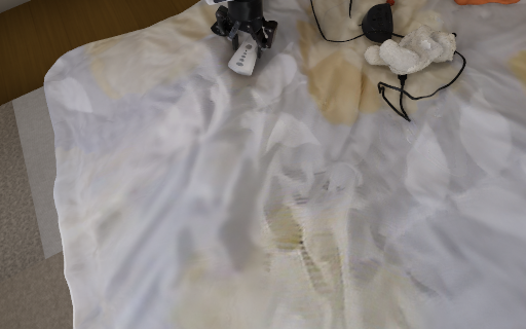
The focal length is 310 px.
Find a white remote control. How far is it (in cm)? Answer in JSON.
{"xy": [248, 50], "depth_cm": 74.0}
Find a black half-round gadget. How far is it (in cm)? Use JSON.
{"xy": [383, 22], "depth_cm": 74.7}
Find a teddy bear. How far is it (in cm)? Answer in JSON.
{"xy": [438, 44], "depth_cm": 65.6}
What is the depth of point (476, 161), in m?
0.612
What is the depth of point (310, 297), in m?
0.538
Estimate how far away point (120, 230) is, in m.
0.619
